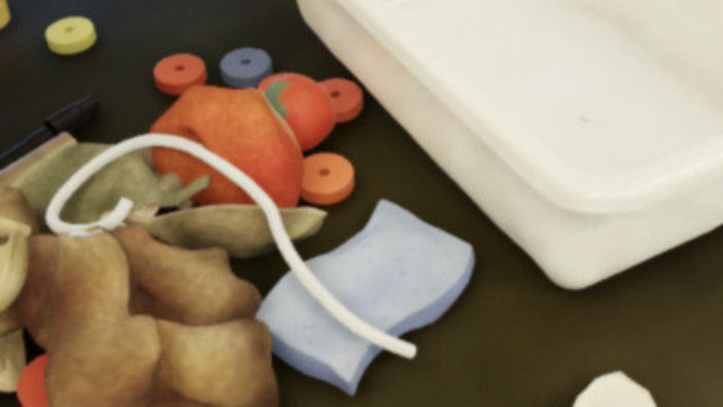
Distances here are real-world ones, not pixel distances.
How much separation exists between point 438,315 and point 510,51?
0.821ft

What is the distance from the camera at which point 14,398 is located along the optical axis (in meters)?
0.40

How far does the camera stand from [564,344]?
0.42 metres

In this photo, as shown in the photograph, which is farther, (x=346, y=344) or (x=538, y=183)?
(x=346, y=344)

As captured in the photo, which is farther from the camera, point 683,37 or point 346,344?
point 683,37

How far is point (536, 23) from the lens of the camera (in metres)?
0.63

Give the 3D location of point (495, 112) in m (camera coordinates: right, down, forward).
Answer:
(0.065, -0.044, 0.398)

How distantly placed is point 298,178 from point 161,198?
78 millimetres

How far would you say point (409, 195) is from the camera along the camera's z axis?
0.50m

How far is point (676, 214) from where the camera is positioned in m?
0.42

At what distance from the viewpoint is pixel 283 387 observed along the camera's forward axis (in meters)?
0.41

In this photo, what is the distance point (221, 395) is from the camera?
14.49 inches

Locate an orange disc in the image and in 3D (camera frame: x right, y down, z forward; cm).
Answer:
(335,185), at (-1.6, -1.1, 49.3)

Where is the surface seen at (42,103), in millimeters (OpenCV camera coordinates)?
(-230, -72, 576)

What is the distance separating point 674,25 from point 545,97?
10.4 centimetres

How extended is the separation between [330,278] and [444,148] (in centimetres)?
10.2

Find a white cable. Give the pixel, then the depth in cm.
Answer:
(298,269), 40.3 cm

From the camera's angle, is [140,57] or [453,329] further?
[140,57]

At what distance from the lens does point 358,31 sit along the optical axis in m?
0.51
